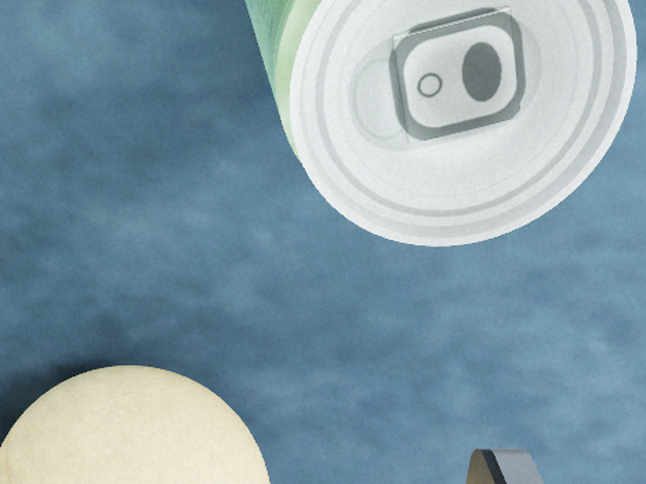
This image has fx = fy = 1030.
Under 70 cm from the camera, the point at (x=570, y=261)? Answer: Yep
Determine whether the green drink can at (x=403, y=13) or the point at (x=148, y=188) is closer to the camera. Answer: The green drink can at (x=403, y=13)
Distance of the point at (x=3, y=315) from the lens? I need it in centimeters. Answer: Roughly 33.3 cm
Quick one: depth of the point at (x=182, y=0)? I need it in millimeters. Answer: Roughly 296 mm
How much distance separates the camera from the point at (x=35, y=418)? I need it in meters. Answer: Roughly 0.298 m
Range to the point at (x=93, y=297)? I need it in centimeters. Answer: Roughly 33.5 cm
